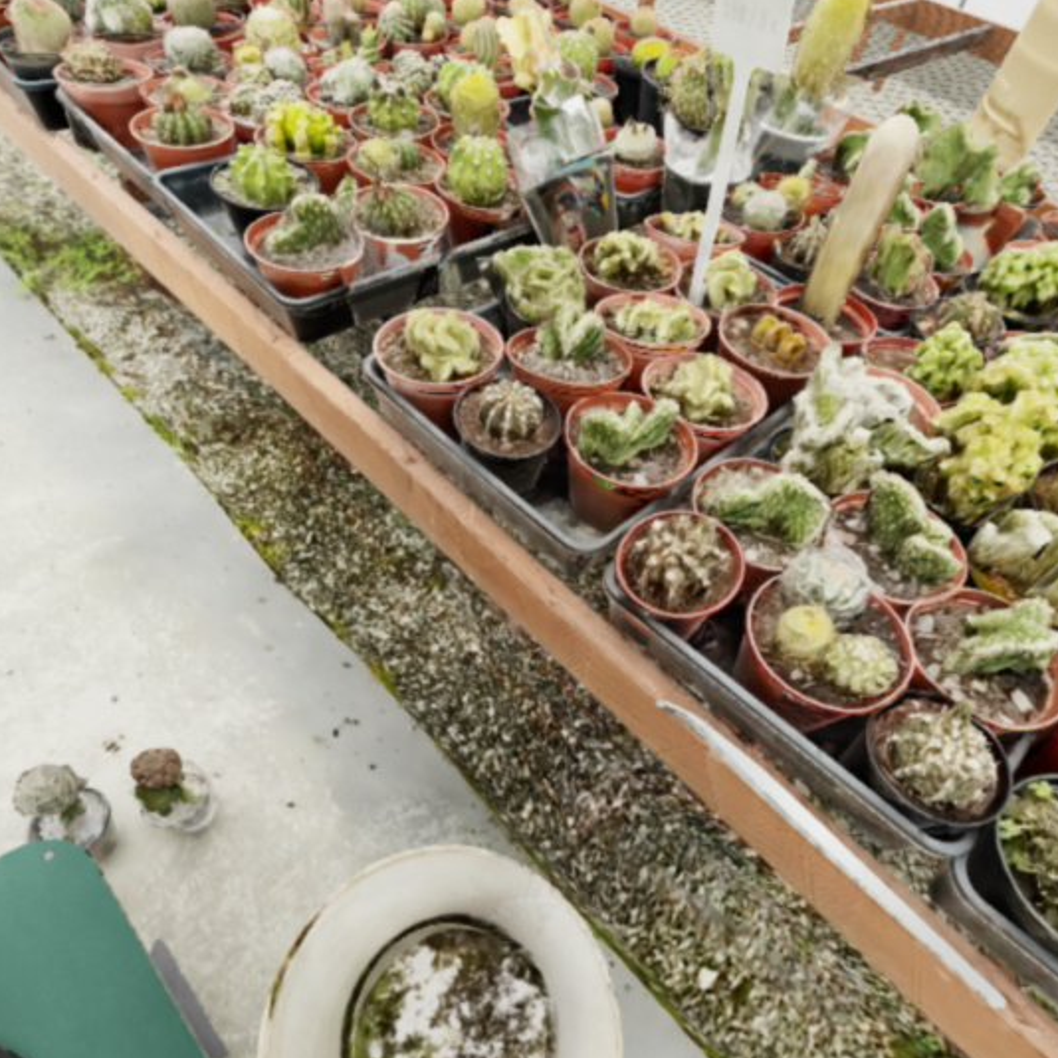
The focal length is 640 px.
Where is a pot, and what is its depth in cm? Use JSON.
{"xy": [321, 250], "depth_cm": 57.3}
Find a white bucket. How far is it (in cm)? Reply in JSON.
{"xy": [387, 1037], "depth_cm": 87.5}
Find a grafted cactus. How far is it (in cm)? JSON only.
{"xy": [567, 187], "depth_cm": 60.0}
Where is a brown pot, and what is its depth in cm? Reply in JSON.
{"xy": [633, 468], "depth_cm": 46.6}
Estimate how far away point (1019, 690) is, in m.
0.387
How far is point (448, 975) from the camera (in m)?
0.919
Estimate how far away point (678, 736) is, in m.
0.437
